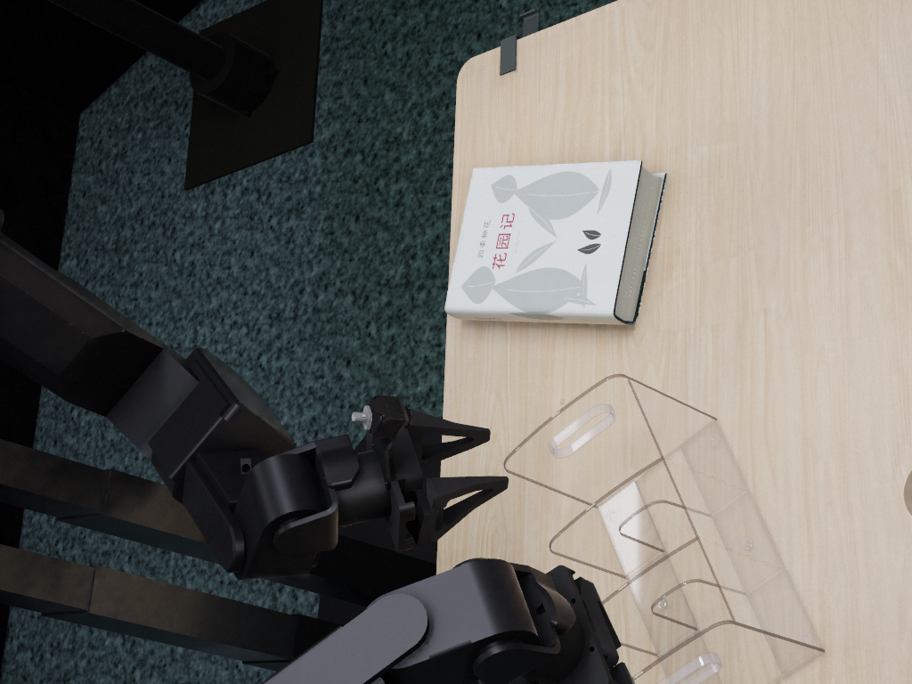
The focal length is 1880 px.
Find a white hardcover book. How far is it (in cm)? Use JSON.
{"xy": [519, 252], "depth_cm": 179.0}
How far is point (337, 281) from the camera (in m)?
3.002
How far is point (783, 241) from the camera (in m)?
1.633
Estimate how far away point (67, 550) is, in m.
3.277
